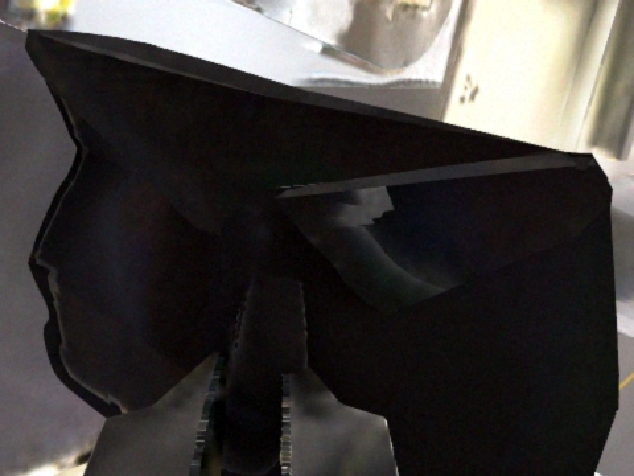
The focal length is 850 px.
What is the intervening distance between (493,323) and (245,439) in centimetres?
4.5

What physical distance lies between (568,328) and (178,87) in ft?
0.383

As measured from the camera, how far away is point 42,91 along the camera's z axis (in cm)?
30.9

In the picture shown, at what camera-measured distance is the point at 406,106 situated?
0.537 meters

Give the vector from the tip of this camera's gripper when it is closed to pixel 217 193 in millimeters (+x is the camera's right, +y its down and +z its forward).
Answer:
(-15, -32, 70)

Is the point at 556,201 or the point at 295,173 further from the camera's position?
the point at 295,173

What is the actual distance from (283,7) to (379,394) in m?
0.293

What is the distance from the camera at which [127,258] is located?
266 millimetres

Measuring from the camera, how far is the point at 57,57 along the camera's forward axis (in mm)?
258

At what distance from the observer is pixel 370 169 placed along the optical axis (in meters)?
0.170

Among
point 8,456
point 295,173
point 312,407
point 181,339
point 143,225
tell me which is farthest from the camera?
point 8,456

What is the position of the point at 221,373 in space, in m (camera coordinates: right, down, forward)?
(-0.014, 0.020, 0.126)

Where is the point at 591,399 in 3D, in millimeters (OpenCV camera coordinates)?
(46, 27, 144)

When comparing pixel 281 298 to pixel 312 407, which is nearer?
pixel 312 407

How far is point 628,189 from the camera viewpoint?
3.202 ft

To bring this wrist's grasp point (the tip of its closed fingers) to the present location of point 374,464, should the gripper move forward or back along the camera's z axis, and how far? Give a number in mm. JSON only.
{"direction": "back", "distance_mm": 47}

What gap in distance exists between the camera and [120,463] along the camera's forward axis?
0.316ft

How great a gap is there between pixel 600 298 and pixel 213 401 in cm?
7.1

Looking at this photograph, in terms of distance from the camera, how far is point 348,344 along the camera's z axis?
0.138m

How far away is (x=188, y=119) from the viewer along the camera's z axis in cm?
20.9

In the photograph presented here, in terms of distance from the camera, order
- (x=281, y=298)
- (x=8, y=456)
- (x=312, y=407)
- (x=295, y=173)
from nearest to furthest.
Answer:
(x=312, y=407) < (x=281, y=298) < (x=295, y=173) < (x=8, y=456)

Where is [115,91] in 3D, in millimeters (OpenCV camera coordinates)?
(-56, -41, 233)

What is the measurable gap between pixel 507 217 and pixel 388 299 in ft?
0.076

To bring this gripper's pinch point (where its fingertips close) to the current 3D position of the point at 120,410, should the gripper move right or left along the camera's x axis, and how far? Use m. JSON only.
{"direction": "left", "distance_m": 0.054}

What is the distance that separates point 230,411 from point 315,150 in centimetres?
6.8

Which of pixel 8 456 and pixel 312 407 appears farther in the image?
pixel 8 456

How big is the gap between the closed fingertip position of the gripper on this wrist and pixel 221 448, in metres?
0.021
